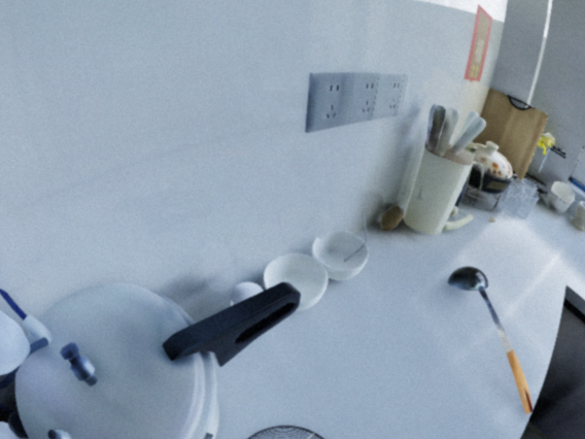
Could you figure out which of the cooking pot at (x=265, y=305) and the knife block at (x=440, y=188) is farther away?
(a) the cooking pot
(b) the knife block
b
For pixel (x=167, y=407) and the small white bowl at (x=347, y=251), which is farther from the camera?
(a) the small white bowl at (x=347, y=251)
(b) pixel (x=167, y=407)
a
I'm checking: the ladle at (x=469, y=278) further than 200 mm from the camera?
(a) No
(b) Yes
b
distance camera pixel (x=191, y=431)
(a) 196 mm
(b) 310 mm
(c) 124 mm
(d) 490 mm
a
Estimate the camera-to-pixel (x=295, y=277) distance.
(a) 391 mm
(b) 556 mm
b
